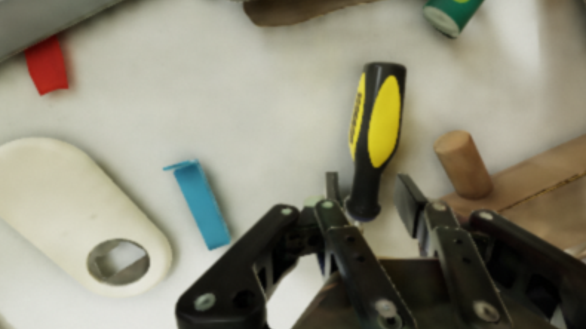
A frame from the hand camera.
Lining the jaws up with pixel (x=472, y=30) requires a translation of 71 mm right and 95 mm up.
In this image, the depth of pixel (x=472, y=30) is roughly 169 mm.
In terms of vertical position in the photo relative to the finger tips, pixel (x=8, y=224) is further down.
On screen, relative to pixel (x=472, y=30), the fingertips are lower.
